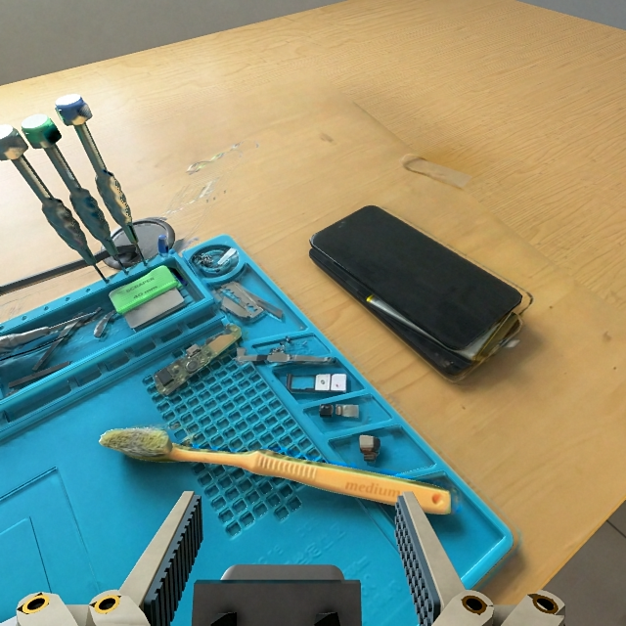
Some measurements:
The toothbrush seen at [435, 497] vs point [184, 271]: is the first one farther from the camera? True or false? false
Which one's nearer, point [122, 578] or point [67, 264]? point [122, 578]
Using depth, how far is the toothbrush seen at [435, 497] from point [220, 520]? 11.2 cm
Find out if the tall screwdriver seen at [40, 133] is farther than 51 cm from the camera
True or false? false
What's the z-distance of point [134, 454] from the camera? 25.3 cm
